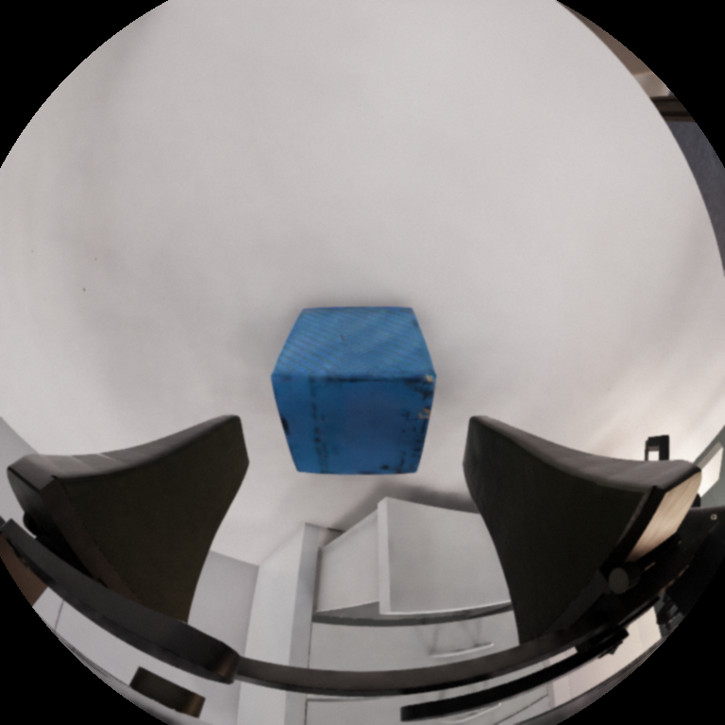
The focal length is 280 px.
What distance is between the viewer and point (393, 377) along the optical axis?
7.9 cm

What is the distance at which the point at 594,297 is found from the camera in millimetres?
113

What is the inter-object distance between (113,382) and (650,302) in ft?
1.212

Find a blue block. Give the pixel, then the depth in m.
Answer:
[331,377], 0.079 m

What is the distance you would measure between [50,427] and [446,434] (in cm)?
46.2

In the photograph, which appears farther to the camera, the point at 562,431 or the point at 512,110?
the point at 562,431

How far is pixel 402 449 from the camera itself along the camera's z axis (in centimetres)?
9.7

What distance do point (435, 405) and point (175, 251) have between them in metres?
0.156

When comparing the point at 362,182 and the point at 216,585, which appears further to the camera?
the point at 216,585

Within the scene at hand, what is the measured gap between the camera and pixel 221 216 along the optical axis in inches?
3.84

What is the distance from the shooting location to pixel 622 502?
0.082 ft

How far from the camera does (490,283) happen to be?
11.3 cm

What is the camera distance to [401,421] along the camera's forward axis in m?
0.089

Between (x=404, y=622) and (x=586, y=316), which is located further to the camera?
(x=404, y=622)

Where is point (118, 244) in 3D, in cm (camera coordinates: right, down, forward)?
(-12.6, -6.1, 9.9)

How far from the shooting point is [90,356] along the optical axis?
0.137m

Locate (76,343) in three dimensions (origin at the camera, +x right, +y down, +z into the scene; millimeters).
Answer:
(-208, -14, 131)

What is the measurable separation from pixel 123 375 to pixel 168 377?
45 millimetres
